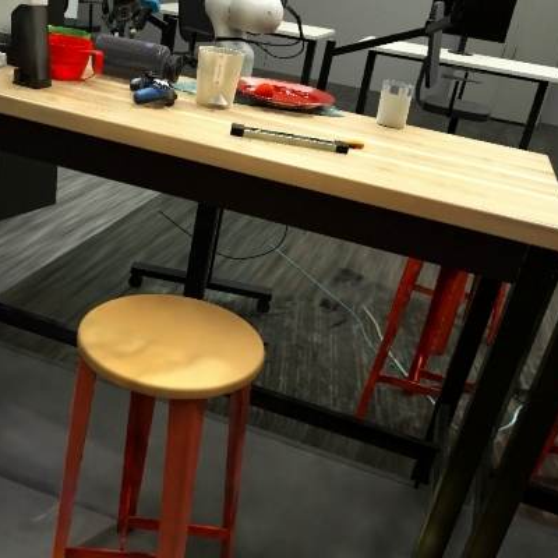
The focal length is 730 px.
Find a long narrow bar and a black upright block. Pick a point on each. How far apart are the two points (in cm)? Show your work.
Long narrow bar: pixel (295, 138), depth ≈ 137.5 cm
Black upright block: pixel (36, 74), depth ≈ 147.8 cm
Gap across the image ≈ 53.1 cm
Depth gap = 147.8 - 137.5 = 10.3 cm
Straight-line distance = √(gap across the image² + depth gap²) = √(53.1² + 10.3²) = 54.1 cm
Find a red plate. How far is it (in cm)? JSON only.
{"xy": [293, 92], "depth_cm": 181.6}
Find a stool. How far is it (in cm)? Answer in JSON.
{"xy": [442, 288], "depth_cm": 228.1}
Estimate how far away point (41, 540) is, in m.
1.70
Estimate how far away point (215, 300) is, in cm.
293.9
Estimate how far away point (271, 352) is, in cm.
262.2
